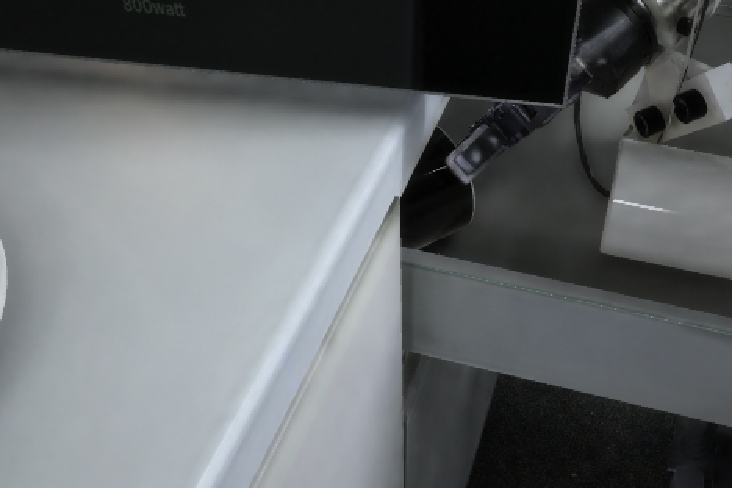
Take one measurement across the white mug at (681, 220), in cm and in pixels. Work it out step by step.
Actual size ≈ 7.9 cm
Opposite edges: (673, 267), (695, 152)
Size in the image = √((695 - 673)² + (267 - 152)²) = 117 px
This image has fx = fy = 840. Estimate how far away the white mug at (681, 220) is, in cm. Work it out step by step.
Depth = focal length · actual size / size in the image = 840 · 7.9 / 117 = 56.7 cm
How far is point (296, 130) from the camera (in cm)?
36.7
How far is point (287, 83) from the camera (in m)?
0.40
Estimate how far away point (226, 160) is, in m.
0.35
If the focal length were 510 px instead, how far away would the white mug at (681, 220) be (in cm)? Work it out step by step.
Depth = focal length · actual size / size in the image = 510 · 7.9 / 117 = 34.4 cm
